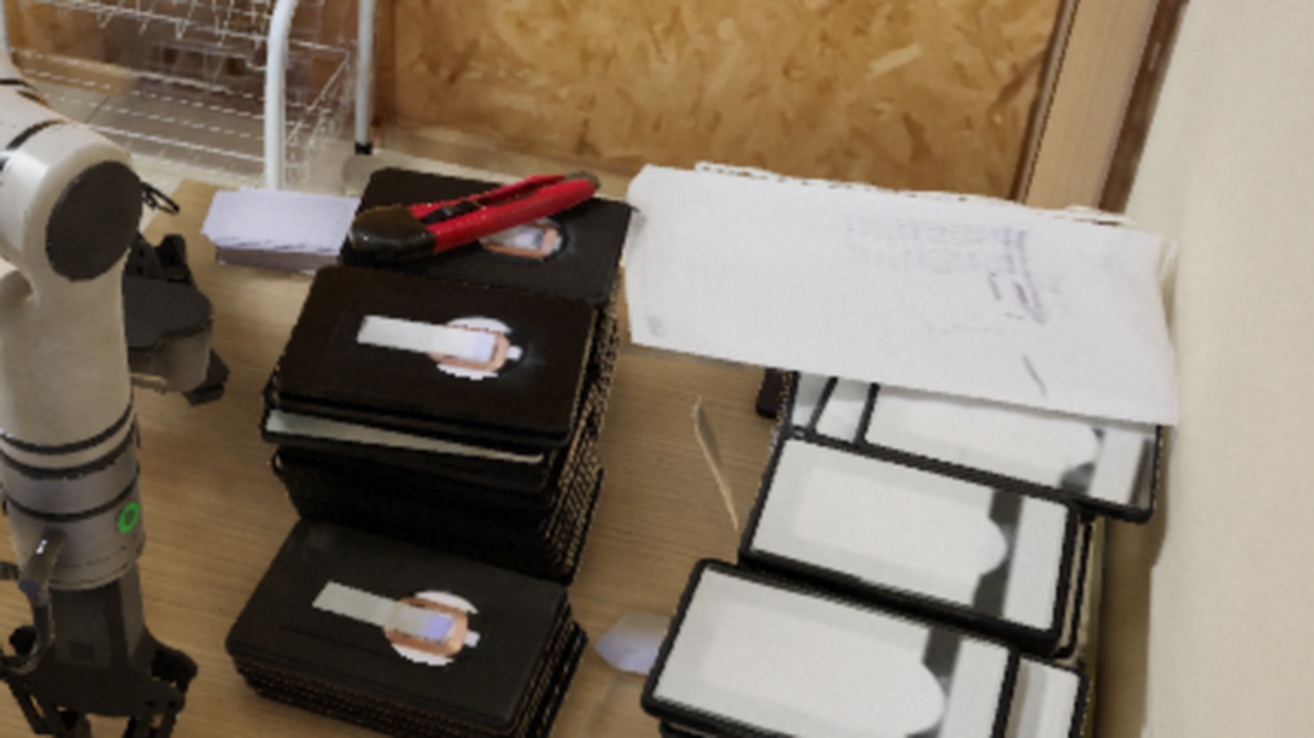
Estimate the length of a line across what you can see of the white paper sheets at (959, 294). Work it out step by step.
True size ≈ 30.3 cm
Edges: (625, 253), (1164, 320)
Size in pixels = sqrt((1164 - 625)^2 + (320 - 253)^2) = 543 px
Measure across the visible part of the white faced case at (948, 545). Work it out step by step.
True size ≈ 15.3 cm
Edges: (755, 494), (1070, 578)
Size in pixels = sqrt((1070 - 755)^2 + (578 - 494)^2) = 326 px
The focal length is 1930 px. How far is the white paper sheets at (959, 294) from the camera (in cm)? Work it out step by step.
Depth = focal length * true size / size in pixels = 1930 * 30.3 / 543 = 107.7 cm
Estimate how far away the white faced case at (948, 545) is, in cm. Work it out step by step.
Depth = focal length * true size / size in pixels = 1930 * 15.3 / 326 = 90.6 cm
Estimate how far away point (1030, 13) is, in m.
2.410
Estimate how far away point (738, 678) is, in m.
0.850
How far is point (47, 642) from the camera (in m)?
0.796
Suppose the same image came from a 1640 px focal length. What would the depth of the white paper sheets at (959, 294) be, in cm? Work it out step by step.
Depth = focal length * true size / size in pixels = 1640 * 30.3 / 543 = 91.5 cm
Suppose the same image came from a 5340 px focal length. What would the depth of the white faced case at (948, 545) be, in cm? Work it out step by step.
Depth = focal length * true size / size in pixels = 5340 * 15.3 / 326 = 250.6 cm
